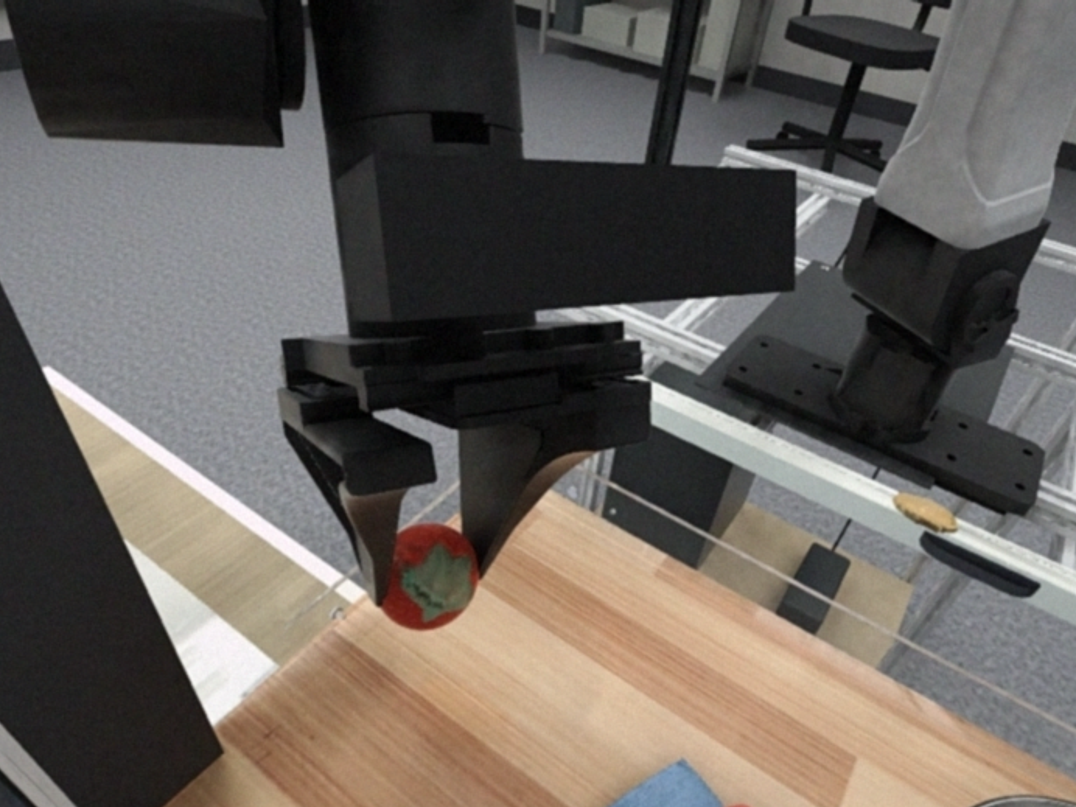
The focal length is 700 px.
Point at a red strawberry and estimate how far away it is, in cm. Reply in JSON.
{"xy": [415, 602], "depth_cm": 25.6}
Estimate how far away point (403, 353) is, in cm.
16.8
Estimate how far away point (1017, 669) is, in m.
1.063
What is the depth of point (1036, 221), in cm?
34.3
